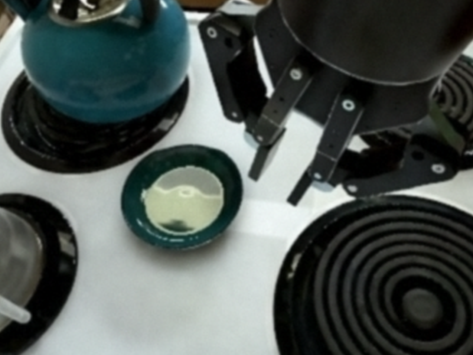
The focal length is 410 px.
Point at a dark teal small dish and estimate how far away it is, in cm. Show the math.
Position in the image: (196, 176)
Edges: (121, 196), (242, 196)
Span in the image = 242 − 121 = 121 px
Real span ≈ 12.6 cm
Depth = focal length × real span ÷ span in the image = 410 × 12.6 ÷ 121 = 42.7 cm
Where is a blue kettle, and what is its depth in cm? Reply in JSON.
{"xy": [121, 84], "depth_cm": 43.8}
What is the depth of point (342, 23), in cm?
12.7
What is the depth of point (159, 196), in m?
0.445
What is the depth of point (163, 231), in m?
0.422
